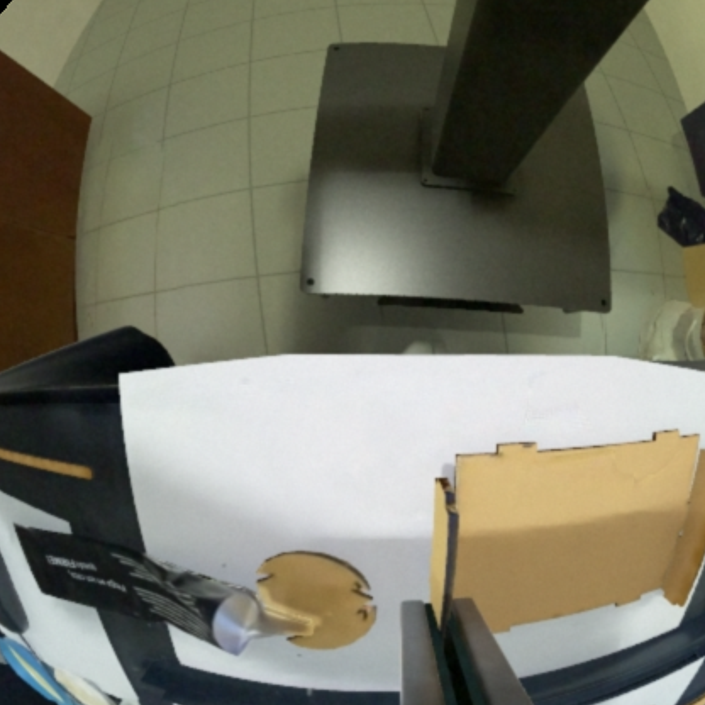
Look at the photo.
Query: The tan wooden panel at pixel 617,509 and the black glue tube at pixel 134,588, which one is more close to the robot fingers? Reply in plain English.
Result: The tan wooden panel, it's closer.
Query: What lateral offset separates the round tan wooden disc at pixel 336,580 from the gripper's fingertips in millimetres? Reply in plain English.
Result: 33 mm left.
Query: Would the hand remain short of the round tan wooden disc at pixel 336,580 following a 80 mm forward move along its axis?
Result: no
